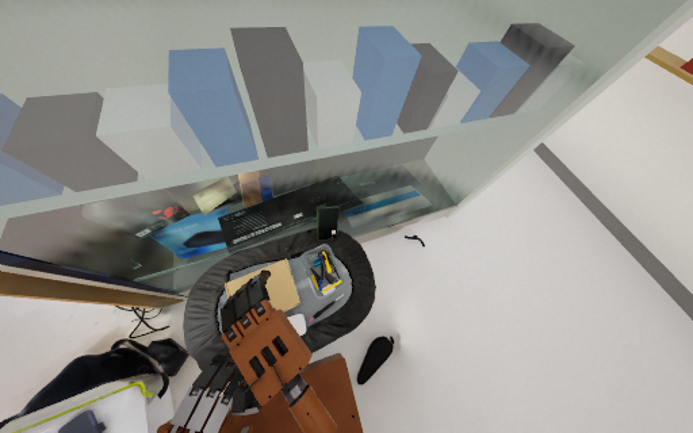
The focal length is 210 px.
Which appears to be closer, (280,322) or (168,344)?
(280,322)

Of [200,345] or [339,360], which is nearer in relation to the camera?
[200,345]

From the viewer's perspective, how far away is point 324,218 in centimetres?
76.2

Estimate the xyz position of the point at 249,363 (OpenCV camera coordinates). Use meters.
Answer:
(-0.194, 0.294, 0.411)

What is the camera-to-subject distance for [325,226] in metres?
0.783

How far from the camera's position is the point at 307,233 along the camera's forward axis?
0.825 metres

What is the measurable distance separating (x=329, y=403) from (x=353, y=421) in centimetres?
9.2

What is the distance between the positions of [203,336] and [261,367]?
0.345 m

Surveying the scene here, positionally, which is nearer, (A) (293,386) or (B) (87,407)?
(A) (293,386)

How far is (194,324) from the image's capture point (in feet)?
2.097

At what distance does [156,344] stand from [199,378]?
24.72 inches

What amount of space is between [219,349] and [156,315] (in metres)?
0.635

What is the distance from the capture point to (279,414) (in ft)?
2.120

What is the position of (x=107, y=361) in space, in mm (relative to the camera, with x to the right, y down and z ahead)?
(-928, 565, 798)

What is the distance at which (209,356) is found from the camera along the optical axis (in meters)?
0.606

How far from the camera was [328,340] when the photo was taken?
659 millimetres

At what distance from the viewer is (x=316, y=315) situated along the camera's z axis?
2.235ft
